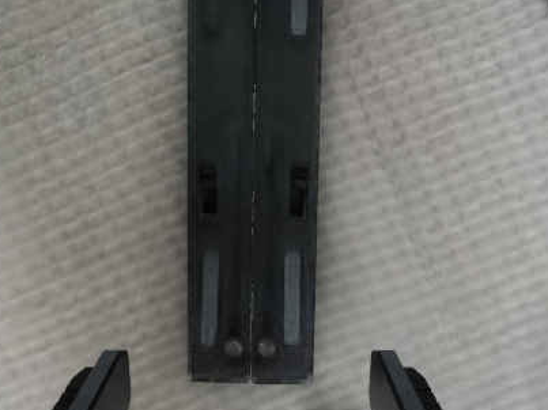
Query: Checking: how far is the black folding stand near (287, 23) from my camera right now?
[A] 189 mm
[B] 321 mm
Result: A
Query: What depth does the camera see point (223, 84) at?
[A] 191 mm
[B] 419 mm
[C] 919 mm
[D] 87 mm
Result: A
Query: Length of the straight line joining the black folding stand near (287, 23) and point (94, 217)?
[A] 133 mm
[B] 207 mm
Result: A
Query: Estimate depth: point (288, 363).
[A] 828 mm
[B] 106 mm
[C] 417 mm
[D] 210 mm
Result: D
Query: Estimate depth: point (94, 217).
[A] 214 mm
[B] 133 mm
Result: A
Query: Find the depth of point (109, 213).
[A] 215 mm
[B] 143 mm
Result: A
Query: Find the depth of point (380, 128).
[A] 107 mm
[B] 53 mm
[C] 215 mm
[D] 431 mm
Result: C
